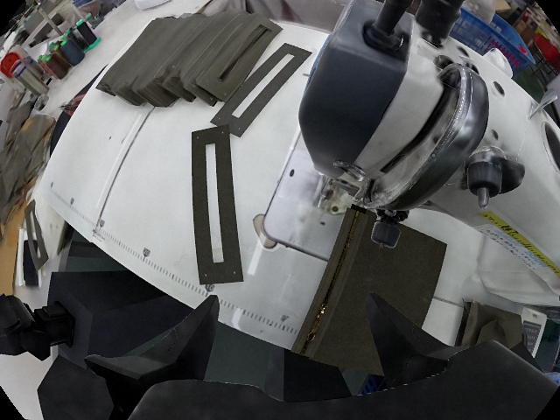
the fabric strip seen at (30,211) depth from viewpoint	33 cm
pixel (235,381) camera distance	84 cm
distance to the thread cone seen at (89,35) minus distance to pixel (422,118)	35 cm
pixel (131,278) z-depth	48 cm
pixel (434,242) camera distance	25 cm
